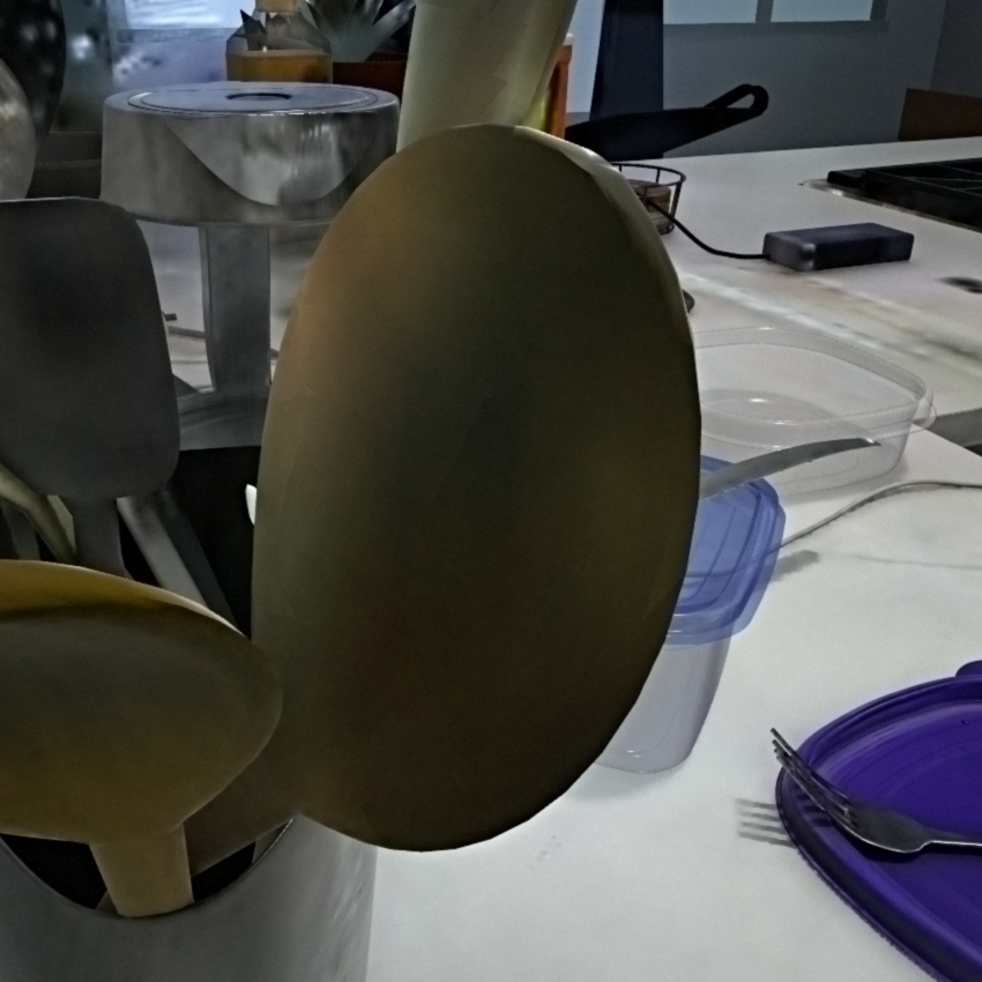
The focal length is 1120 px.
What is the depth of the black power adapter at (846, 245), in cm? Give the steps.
Real size ≈ 15.1 cm
Endpoints: (769, 254), (913, 239)
Size in the image = sqrt((913 - 769)^2 + (254 - 239)^2) = 145 px
Depth = focal length * real size / size in the image = 1120 * 15.1 / 145 = 116.6 cm
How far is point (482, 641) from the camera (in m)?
0.128
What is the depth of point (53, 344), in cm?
30.0
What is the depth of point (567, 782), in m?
0.116
